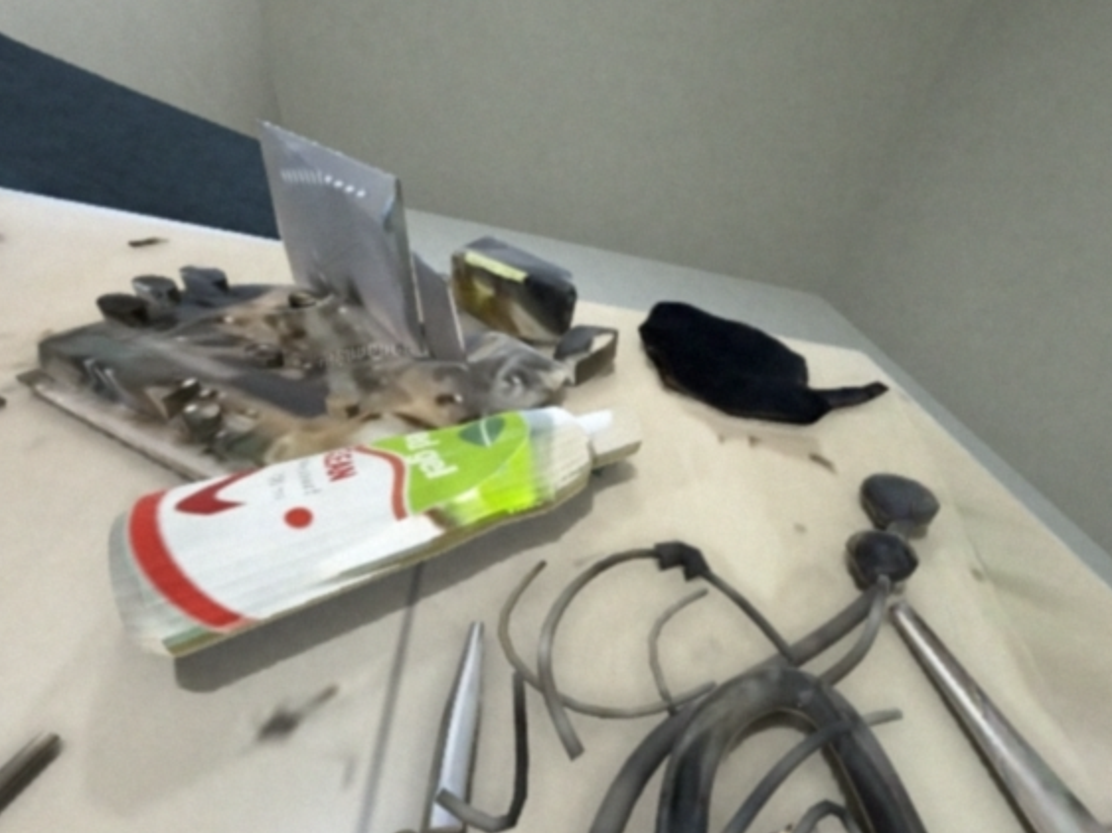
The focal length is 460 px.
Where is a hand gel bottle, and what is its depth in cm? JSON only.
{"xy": [243, 567], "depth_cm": 12.6}
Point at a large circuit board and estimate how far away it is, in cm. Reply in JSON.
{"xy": [392, 318], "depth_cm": 25.0}
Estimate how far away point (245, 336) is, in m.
0.23
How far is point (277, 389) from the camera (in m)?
0.21
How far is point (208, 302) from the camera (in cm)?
23.9
